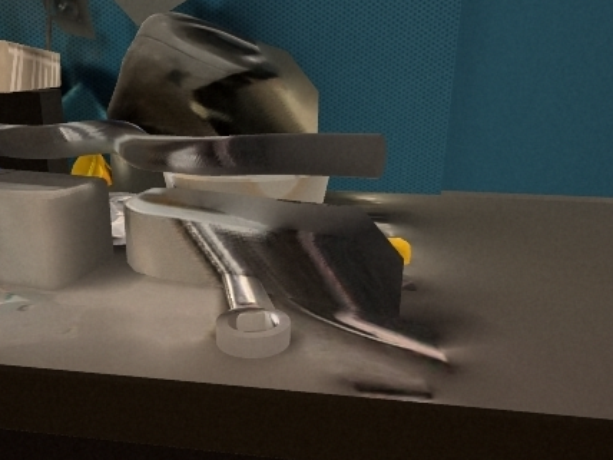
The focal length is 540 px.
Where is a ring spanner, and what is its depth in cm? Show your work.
Position in the image: (254, 317)
Opposite edges: (220, 314), (290, 322)
Apparent span = √((290 - 220)² + (322 - 314)²) = 70 px
Actual span ≈ 3.9 cm
Depth = focal length · actual span / apparent span = 540 · 3.9 / 70 = 30.1 cm
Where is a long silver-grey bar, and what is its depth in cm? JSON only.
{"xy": [264, 152], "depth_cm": 31.1}
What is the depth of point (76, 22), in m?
0.655
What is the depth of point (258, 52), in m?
0.631
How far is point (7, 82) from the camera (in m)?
0.438
